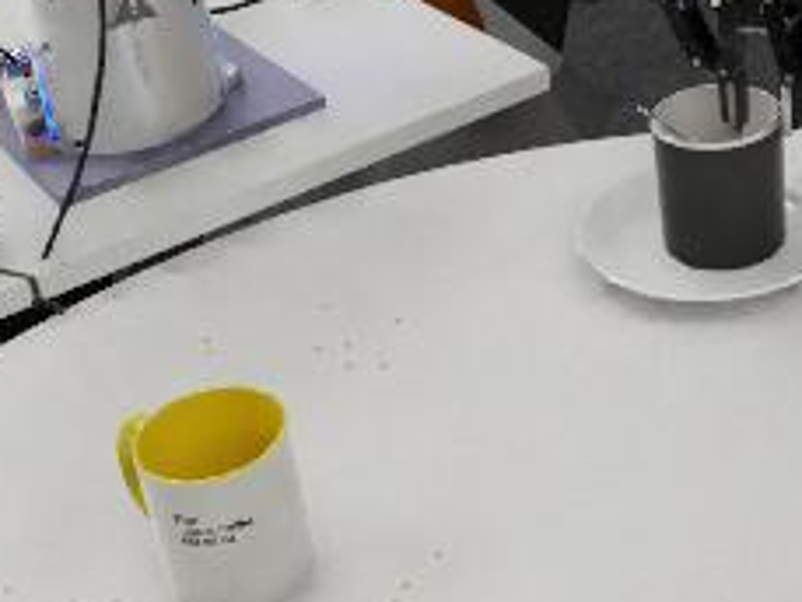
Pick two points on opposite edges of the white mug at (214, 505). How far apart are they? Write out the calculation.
Actual size: about 8.1 cm
Edges: (150, 521), (304, 483)
Apparent size = sqrt((304 - 150)^2 + (521 - 483)^2) = 159 px
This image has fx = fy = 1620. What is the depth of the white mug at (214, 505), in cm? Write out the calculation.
Distance from the camera = focal length * actual size / apparent size = 1620 * 8.1 / 159 = 82.5 cm
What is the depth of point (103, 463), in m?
0.997
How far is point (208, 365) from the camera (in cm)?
107.7
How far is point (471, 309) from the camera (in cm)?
110.2
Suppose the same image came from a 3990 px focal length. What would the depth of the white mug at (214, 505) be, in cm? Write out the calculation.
Distance from the camera = focal length * actual size / apparent size = 3990 * 8.1 / 159 = 203.3 cm
